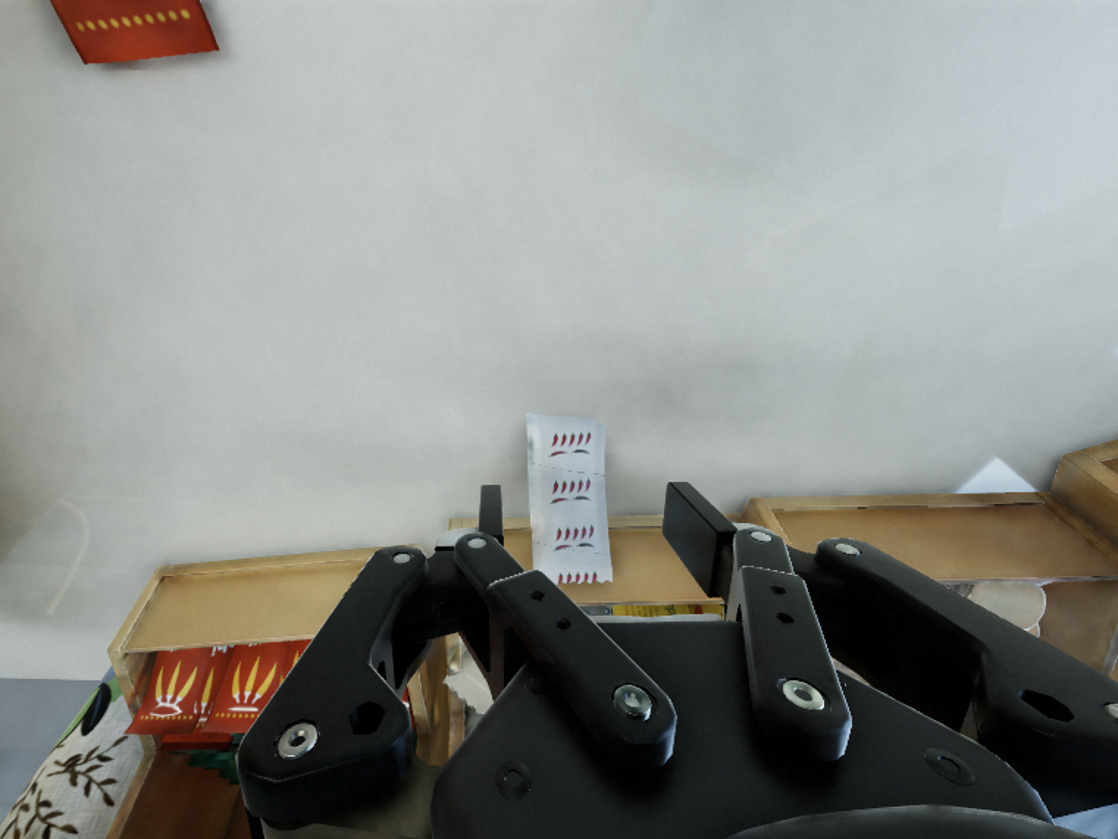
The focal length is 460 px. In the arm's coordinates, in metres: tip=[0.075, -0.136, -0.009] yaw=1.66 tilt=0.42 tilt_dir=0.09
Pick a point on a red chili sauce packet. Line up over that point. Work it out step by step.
Red chili sauce packet: at (175, 666)
Going straight down, the gripper lands at: (561, 412)
Offset right in the picture ≈ -0.211 m
Offset up in the picture ≈ -0.140 m
Picture right, in the arm's axes = (cos(yaw), sin(yaw)) = (cos(1.66), sin(1.66)) = (-0.089, 0.996)
Picture up, in the arm's axes = (-sin(yaw), cos(yaw)) = (-0.996, -0.089)
Move = offset right × picture right + offset up × picture up = -0.211 × (-0.089, 0.996) + (-0.140) × (-0.996, -0.089) = (0.158, -0.198) m
New position = tip + move = (0.075, -0.136) + (0.158, -0.198) = (0.233, -0.334) m
Distance to move = √(0.158² + (-0.198)²) = 0.253 m
Lined up before the move (within 0.02 m)? 0.253 ≥ 0.02, so no
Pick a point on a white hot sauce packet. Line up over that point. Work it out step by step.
White hot sauce packet: at (566, 535)
Going straight down, the gripper lands at: (561, 412)
Offset right in the picture ≈ 0.003 m
Offset up in the picture ≈ -0.049 m
Picture right, in the arm's axes = (cos(yaw), sin(yaw)) = (cos(1.66), sin(1.66)) = (-0.089, 0.996)
Picture up, in the arm's axes = (-sin(yaw), cos(yaw)) = (-0.996, -0.089)
Move = offset right × picture right + offset up × picture up = 0.003 × (-0.089, 0.996) + (-0.049) × (-0.996, -0.089) = (0.049, 0.007) m
New position = tip + move = (0.075, -0.136) + (0.049, 0.007) = (0.124, -0.129) m
Distance to move = √(0.049² + 0.007²) = 0.049 m
Lined up before the move (within 0.02 m)? 0.049 ≥ 0.02, so no
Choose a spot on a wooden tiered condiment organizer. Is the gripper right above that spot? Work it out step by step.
Wooden tiered condiment organizer: at (243, 606)
Going straight down, the gripper lands at: (561, 412)
Offset right in the picture ≈ -0.172 m
Offset up in the picture ≈ -0.111 m
Picture right, in the arm's axes = (cos(yaw), sin(yaw)) = (cos(1.66), sin(1.66)) = (-0.089, 0.996)
Picture up, in the arm's axes = (-sin(yaw), cos(yaw)) = (-0.996, -0.089)
Move = offset right × picture right + offset up × picture up = -0.172 × (-0.089, 0.996) + (-0.111) × (-0.996, -0.089) = (0.126, -0.161) m
New position = tip + move = (0.075, -0.136) + (0.126, -0.161) = (0.201, -0.297) m
Distance to move = √(0.126² + (-0.161)²) = 0.204 m
Lined up (within 0.02 m)? 0.204 ≥ 0.02, so no
